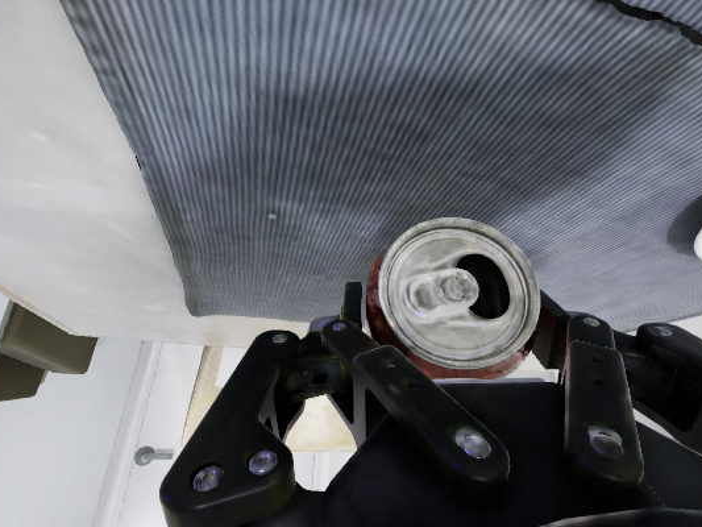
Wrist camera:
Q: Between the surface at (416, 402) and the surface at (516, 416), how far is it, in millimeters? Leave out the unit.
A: 24
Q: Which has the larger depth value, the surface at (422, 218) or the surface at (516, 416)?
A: surface at (422, 218)
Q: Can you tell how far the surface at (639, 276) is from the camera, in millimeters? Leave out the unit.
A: 249
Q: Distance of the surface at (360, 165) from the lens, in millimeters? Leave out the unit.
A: 155
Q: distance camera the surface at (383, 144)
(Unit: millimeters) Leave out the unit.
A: 143
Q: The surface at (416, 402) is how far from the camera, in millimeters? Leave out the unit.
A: 78
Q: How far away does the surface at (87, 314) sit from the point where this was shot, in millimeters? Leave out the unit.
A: 385
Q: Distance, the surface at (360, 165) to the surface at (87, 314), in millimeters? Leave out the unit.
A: 372
